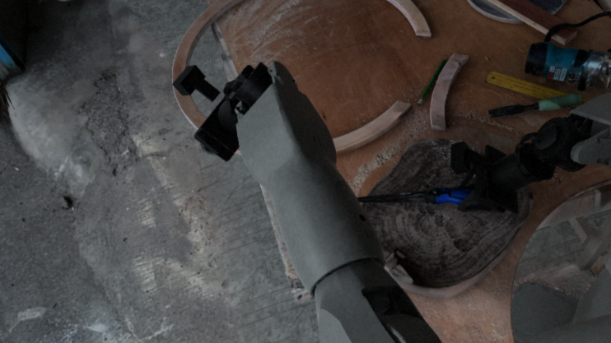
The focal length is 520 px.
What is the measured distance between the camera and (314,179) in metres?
0.610

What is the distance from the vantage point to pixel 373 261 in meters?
0.568

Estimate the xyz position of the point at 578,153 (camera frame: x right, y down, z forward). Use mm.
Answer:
(369, -25, 659)

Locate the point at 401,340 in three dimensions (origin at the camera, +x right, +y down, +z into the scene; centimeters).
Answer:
(9.4, 16.4, 48.3)

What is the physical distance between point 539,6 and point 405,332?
1.017 metres

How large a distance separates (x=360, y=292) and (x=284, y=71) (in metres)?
0.352

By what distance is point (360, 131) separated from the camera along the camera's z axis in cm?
107.7

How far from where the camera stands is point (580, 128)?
73.7 cm

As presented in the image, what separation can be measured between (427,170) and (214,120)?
392mm

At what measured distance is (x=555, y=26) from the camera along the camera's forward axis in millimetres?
1111

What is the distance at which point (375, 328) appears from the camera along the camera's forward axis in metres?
0.496

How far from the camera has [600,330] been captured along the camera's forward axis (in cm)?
34.3

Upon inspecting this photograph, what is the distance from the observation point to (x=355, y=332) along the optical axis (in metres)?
0.498
